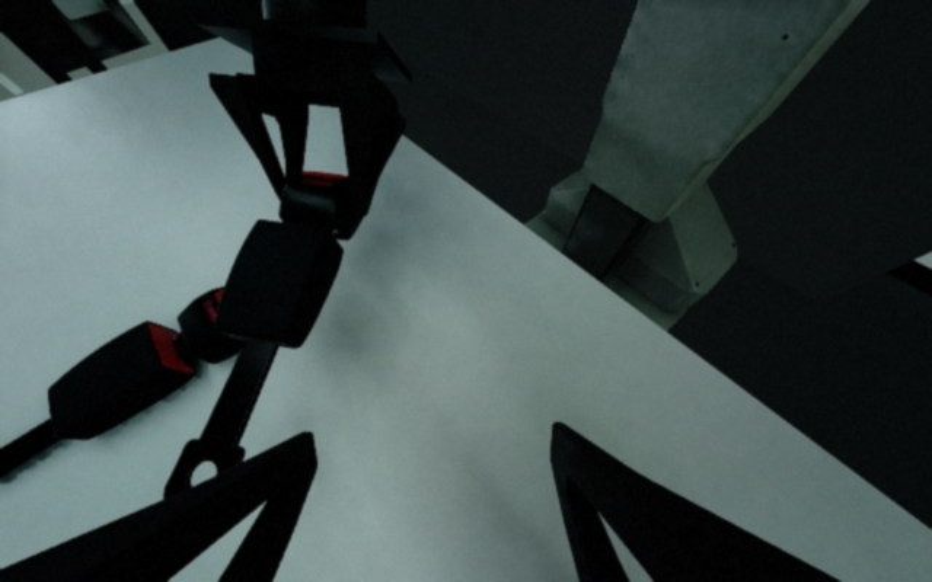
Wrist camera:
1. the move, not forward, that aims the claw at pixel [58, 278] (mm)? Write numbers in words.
Left: three hundred seventy-two millimetres, then up: eleven millimetres
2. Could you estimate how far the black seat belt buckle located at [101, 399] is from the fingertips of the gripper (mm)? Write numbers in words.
Two hundred fifty millimetres
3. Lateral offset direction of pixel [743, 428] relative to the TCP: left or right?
Right
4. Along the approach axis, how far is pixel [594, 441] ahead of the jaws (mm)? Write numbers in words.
Ninety-five millimetres
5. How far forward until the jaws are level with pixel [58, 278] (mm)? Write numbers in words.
One hundred ninety-four millimetres
